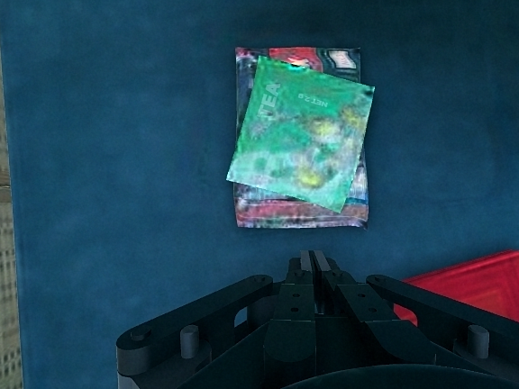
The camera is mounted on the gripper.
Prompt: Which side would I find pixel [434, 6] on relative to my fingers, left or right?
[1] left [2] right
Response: 2

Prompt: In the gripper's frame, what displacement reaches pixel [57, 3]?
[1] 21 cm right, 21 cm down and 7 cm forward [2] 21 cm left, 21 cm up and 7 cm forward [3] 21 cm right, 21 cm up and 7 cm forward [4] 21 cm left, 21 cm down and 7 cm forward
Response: 2

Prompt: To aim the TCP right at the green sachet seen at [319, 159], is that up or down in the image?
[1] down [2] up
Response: 2

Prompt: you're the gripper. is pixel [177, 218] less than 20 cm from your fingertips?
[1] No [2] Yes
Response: 2

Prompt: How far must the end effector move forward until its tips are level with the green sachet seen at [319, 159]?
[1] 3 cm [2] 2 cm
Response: 1

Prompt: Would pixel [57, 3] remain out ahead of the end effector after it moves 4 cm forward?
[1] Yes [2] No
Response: 1

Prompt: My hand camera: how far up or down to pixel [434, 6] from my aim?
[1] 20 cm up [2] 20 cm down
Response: 1

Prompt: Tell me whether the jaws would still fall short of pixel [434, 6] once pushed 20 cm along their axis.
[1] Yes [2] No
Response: 2

